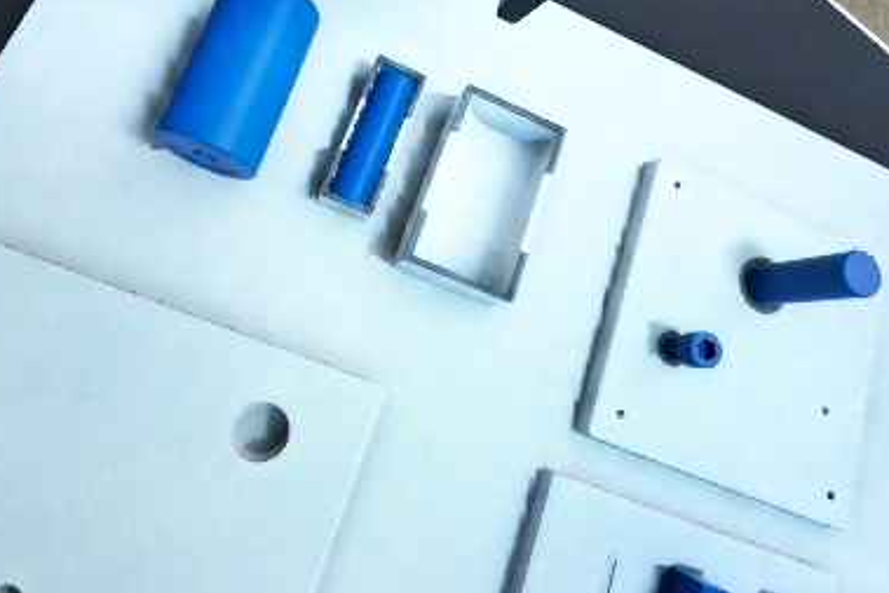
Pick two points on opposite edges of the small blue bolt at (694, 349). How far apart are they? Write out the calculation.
True span ≈ 2.0 cm
Endpoints: (661, 349), (721, 349)
Apparent span = 721 − 661 = 60 px
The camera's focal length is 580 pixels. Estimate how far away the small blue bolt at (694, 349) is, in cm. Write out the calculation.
Distance from the camera = focal length × true span / apparent span = 580 × 2.0 / 60 = 19.3 cm
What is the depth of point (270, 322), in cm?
18.8
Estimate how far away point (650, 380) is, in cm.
20.6
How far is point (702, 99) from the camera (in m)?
0.247
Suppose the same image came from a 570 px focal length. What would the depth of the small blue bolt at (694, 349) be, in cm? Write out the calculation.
Distance from the camera = focal length × true span / apparent span = 570 × 2.0 / 60 = 19.0 cm
